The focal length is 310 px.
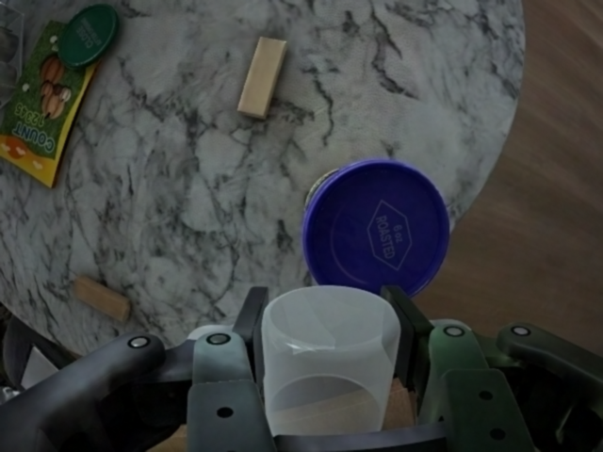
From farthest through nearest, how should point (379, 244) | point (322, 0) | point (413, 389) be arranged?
point (413, 389)
point (322, 0)
point (379, 244)

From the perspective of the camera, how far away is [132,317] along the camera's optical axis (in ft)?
1.004

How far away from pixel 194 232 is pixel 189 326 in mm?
106

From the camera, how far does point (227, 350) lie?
6.1cm

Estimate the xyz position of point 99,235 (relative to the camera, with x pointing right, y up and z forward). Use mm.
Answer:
(-226, -11, 290)

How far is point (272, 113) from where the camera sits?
26.9cm

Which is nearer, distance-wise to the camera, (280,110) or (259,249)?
(280,110)

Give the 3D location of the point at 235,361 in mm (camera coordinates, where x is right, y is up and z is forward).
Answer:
(-14, -28, 57)

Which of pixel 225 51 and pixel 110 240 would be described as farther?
pixel 110 240

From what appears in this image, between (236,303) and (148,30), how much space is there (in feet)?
1.017

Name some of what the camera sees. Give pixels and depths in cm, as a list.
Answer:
- wooden block (107, 303): 28.7 cm
- green round lid (99, 28): 24.1 cm
- book (26, 123): 25.6 cm
- blue lid (385, 232): 16.5 cm

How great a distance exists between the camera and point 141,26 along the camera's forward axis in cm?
25.2

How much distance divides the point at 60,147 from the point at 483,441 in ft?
1.318

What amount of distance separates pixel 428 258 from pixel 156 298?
0.274 metres

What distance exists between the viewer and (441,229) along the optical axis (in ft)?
0.543

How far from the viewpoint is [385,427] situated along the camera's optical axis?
1.197 ft

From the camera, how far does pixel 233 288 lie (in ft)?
0.977

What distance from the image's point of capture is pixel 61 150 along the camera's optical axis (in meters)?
0.267
